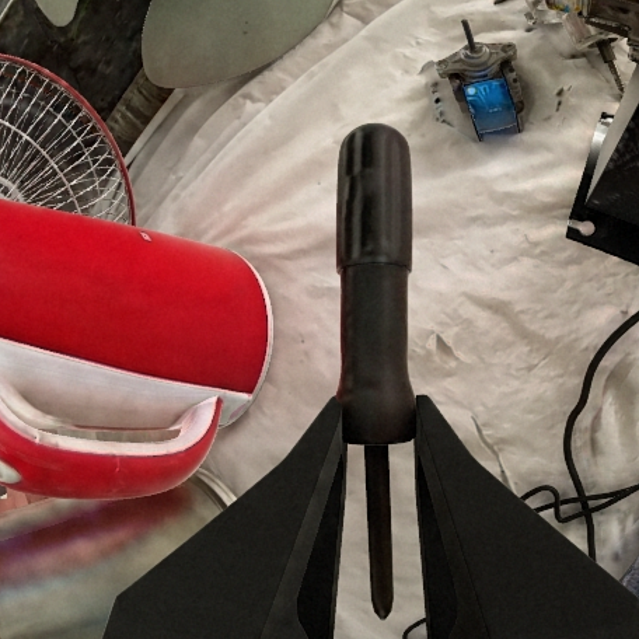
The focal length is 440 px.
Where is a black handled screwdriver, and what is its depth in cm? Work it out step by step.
Position in the image: (367, 317)
Edges: (340, 372), (408, 372)
Apparent size = 408 - 340 = 68 px
True size: about 1.6 cm
Depth = focal length * true size / apparent size = 440 * 1.6 / 68 = 10.4 cm
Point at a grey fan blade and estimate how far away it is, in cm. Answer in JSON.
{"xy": [199, 38], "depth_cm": 35.8}
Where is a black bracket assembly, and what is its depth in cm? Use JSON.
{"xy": [636, 166], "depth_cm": 19.7}
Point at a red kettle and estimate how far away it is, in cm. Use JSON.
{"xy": [128, 318], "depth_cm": 23.1}
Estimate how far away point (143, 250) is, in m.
0.257
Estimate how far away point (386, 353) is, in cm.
10.1
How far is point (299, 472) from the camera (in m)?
0.070
